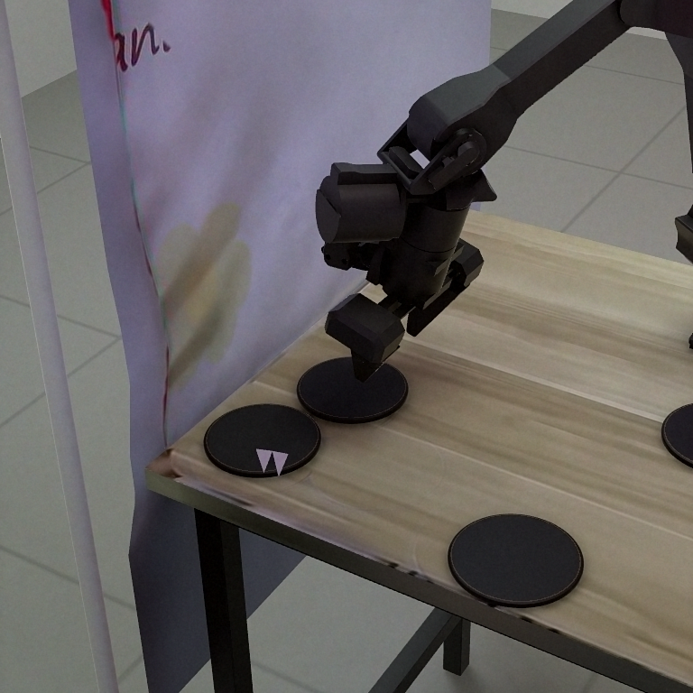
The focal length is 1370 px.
measured depth of the surface at [182, 120]:
116 cm
far object the surface at [53, 647] vs the surface at [448, 255]:
The surface at [53, 647]
camera-to-surface at [102, 18] distance:
104 cm
estimated depth of the surface at [374, 124]:
146 cm
depth to the surface at [229, 459]:
125 cm
the surface at [93, 618] distance from viewpoint:
131 cm
